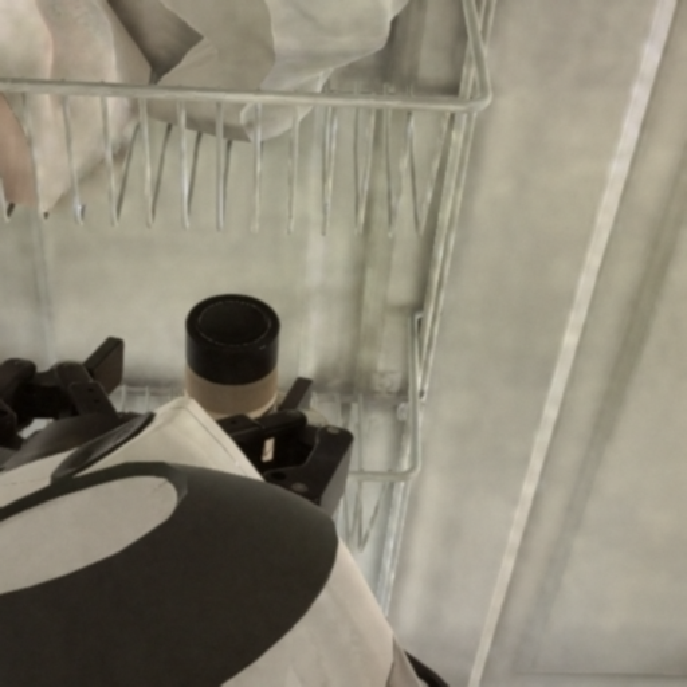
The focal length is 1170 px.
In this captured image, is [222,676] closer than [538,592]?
Yes

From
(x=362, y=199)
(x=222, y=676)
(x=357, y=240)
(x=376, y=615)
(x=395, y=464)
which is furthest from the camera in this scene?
(x=395, y=464)

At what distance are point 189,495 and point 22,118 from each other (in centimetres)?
22.9

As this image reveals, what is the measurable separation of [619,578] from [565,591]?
0.04 meters

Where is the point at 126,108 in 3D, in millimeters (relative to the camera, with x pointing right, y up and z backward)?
(-89, 97, -478)

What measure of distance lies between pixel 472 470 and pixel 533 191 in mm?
207

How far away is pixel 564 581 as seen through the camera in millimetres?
797

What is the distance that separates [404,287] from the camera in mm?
611

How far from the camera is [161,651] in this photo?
0.20m

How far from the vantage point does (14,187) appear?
0.43 metres

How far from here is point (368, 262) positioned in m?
0.61

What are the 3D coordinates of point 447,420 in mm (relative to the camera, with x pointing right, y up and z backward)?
(61, -45, -680)

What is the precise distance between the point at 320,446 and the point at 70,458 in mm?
138

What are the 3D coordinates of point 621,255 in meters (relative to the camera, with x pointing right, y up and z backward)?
(0.146, 0.046, -0.612)

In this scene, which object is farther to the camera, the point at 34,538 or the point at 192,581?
the point at 34,538

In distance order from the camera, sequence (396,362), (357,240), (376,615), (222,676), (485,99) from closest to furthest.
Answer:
1. (222,676)
2. (376,615)
3. (485,99)
4. (357,240)
5. (396,362)

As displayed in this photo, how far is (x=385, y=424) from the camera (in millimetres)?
681

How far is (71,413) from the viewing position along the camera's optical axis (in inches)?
17.93

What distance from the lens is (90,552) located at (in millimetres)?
217

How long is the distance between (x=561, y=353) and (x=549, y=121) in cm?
15.2

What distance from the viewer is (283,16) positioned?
42.7 centimetres

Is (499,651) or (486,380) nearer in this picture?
(486,380)

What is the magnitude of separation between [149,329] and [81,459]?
312mm
